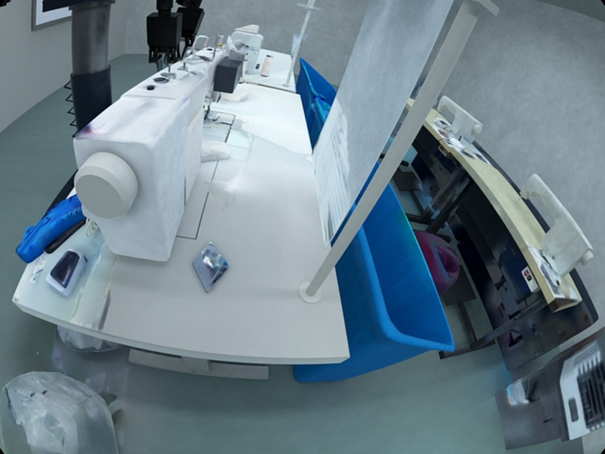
The blue cloth located at (40, 237) appears at a camera distance of 26.2 cm.
The depth of the spot at pixel (125, 228) is 28.5 cm.
For the white sewing machine handwheel located at (97, 197) versus the shiny diamond-shaped packet located at (210, 257), closer to the camera is the white sewing machine handwheel.
The spot at pixel (390, 207) appears at a camera distance of 100.5 cm.
